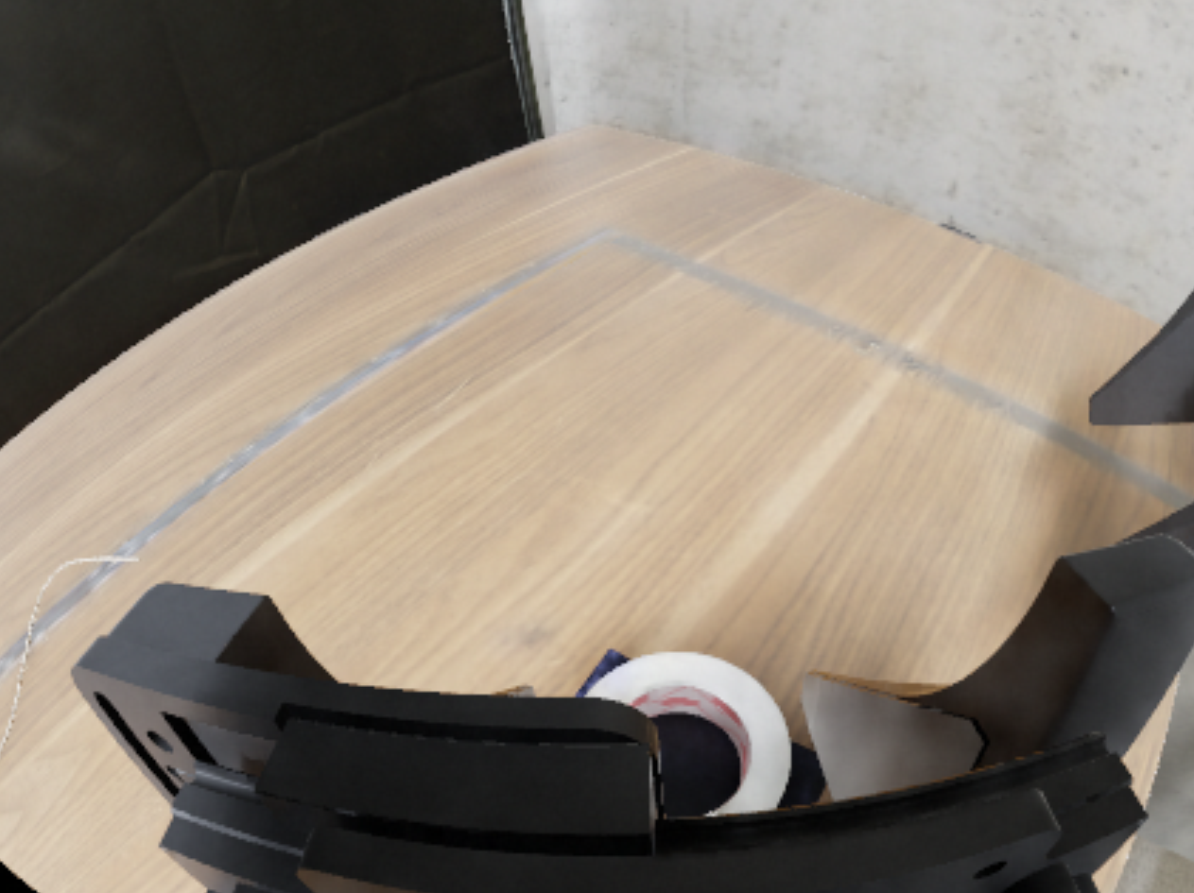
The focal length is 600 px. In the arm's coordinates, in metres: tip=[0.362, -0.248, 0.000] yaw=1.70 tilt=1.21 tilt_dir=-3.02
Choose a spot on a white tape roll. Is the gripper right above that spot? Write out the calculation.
White tape roll: at (653, 690)
Spot straight below the gripper: (671, 738)
Error right in the picture ≈ -0.005 m
Error up in the picture ≈ 0.009 m
Picture right, in the arm's axes = (cos(yaw), sin(yaw)) = (cos(1.70), sin(1.70)) = (-0.129, 0.992)
Picture up, in the arm's axes = (-sin(yaw), cos(yaw)) = (-0.992, -0.129)
Move = error right * picture right + error up * picture up = -0.005 * (-0.129, 0.992) + 0.009 * (-0.992, -0.129) = (-0.008, -0.006) m
Target = tip + move = (0.362, -0.248) + (-0.008, -0.006) = (0.354, -0.254) m
Length of the move = sqrt((-0.008)^2 + (-0.006)^2) = 0.010 m
Lined up (within 0.02 m)? 0.010 < 0.02, so yes
